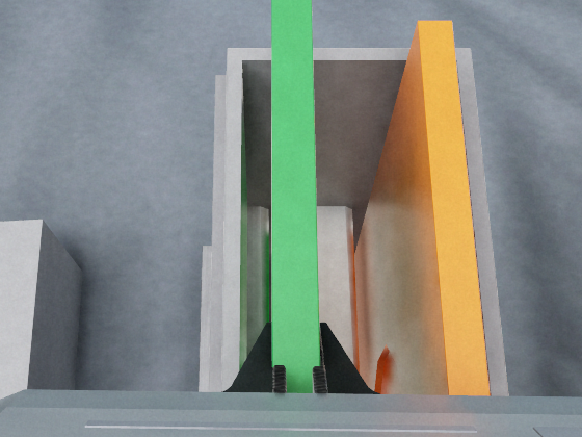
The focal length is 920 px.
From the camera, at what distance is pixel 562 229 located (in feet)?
1.353

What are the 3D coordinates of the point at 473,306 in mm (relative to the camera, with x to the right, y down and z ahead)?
(36, 17, 184)

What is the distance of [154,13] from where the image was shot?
46.8 cm

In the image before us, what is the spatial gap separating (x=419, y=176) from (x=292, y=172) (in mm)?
51

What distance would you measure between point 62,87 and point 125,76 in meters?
0.031

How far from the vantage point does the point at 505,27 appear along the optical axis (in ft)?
1.529

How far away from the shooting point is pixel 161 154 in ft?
1.384

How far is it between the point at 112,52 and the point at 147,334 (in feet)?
0.488

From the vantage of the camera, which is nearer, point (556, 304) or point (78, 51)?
point (556, 304)

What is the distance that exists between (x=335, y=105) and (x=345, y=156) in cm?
3.3

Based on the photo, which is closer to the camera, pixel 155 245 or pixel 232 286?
pixel 232 286

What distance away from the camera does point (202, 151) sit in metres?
0.421

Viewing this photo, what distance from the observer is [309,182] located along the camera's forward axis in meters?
0.165

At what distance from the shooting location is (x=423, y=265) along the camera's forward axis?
20.3 cm

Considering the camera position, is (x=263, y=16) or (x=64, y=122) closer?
(x=64, y=122)

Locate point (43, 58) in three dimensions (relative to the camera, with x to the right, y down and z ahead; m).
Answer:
(-0.124, -0.080, 0.454)

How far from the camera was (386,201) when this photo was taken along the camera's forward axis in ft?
0.863
